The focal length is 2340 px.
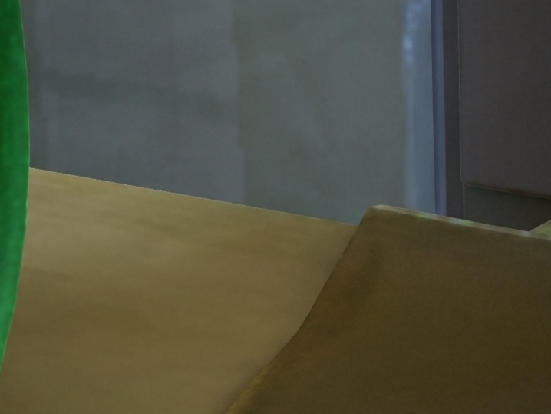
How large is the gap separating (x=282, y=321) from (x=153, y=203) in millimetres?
61

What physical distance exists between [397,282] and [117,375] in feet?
0.188

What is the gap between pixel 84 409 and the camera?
0.384 meters

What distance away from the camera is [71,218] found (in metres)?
0.457

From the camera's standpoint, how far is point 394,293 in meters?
0.416

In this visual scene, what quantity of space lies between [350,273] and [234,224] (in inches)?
1.37

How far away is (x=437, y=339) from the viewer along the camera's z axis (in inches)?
15.68

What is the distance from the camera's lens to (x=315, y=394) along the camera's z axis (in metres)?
0.380

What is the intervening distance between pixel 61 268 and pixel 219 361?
2.01 inches

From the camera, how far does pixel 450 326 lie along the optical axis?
1.321ft

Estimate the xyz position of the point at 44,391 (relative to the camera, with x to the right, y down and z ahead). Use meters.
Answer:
(-0.039, 0.031, 0.390)

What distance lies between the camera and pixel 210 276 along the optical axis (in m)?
0.429

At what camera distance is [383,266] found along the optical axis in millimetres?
427

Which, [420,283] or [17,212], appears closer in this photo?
[17,212]

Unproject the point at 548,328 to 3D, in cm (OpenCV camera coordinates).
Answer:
(4.7, 2.1, 40.0)

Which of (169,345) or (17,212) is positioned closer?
(17,212)

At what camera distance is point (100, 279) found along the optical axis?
43.0 cm

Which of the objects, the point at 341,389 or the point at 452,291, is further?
the point at 452,291

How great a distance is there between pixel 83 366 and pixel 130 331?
0.049ft

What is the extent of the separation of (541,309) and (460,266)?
0.023 m

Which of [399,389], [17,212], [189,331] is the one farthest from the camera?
[189,331]

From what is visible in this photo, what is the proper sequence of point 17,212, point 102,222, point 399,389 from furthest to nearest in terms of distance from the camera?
point 102,222 > point 399,389 > point 17,212

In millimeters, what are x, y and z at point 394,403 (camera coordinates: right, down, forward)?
(19, 32, 375)
